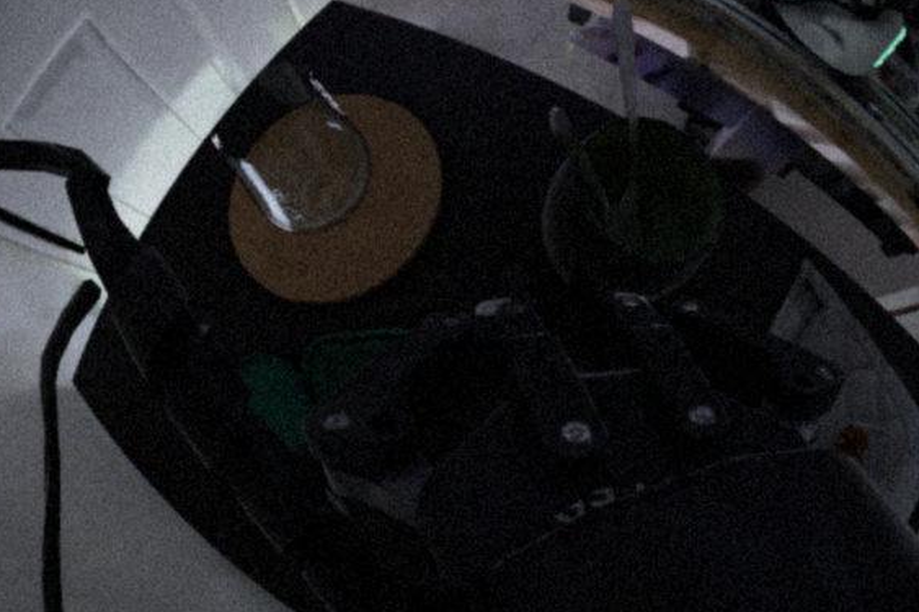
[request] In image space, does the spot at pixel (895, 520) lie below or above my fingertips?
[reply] below
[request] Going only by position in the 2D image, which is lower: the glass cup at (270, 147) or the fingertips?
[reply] the fingertips
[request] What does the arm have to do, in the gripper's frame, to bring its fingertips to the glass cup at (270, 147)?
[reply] left: 17.9cm; up: 4.9cm; forward: 14.6cm
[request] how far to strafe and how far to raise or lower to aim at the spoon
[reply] right: 2.0cm; up: 4.6cm
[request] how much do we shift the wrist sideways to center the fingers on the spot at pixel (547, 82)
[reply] right: 4.1cm
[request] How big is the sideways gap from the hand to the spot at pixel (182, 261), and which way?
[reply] left: 28.5cm
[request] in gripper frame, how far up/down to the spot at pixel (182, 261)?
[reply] down: 4.0cm
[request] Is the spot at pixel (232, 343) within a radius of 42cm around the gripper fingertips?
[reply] yes
